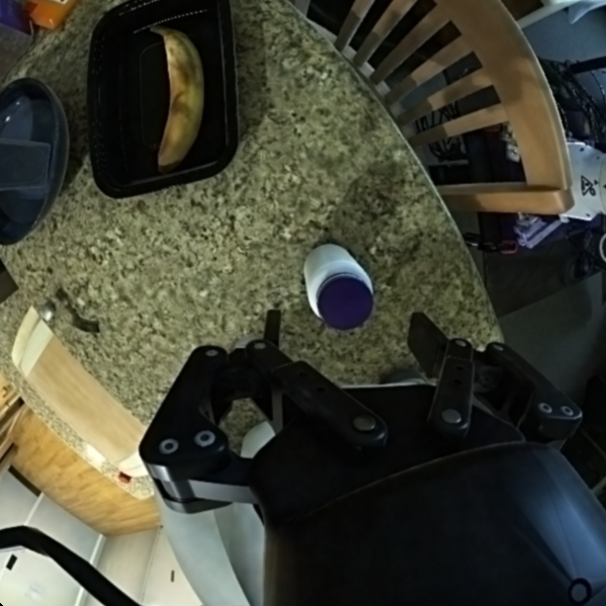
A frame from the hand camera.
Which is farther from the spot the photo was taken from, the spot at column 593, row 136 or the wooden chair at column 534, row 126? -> The spot at column 593, row 136.
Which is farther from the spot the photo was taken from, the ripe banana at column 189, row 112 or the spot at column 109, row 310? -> The spot at column 109, row 310.
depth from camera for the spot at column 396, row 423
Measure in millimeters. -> 78mm.
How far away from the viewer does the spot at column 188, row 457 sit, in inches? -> 2.4in.
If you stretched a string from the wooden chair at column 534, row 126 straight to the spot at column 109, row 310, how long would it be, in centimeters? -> 52.4cm.
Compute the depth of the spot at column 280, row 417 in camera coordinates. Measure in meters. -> 0.097m.
